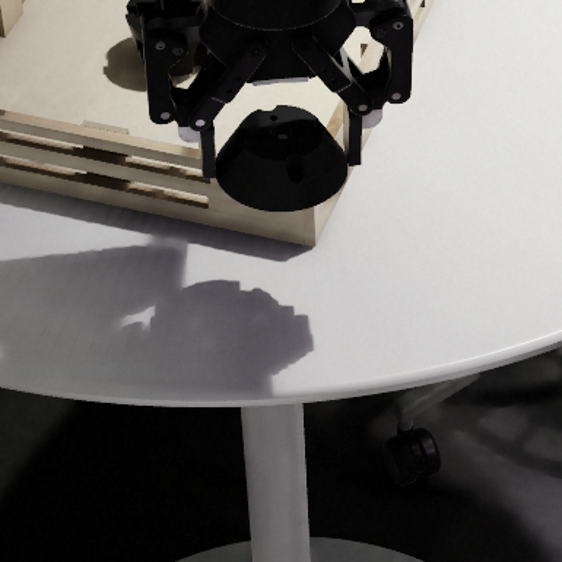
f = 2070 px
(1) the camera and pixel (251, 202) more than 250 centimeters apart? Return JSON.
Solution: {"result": false}
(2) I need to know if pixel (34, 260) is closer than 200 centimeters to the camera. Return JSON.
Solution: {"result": true}
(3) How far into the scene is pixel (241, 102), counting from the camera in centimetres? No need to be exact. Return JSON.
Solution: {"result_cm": 134}
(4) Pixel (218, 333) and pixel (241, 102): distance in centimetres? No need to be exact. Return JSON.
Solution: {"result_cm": 21}
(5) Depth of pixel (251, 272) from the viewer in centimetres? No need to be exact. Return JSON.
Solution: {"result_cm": 123}
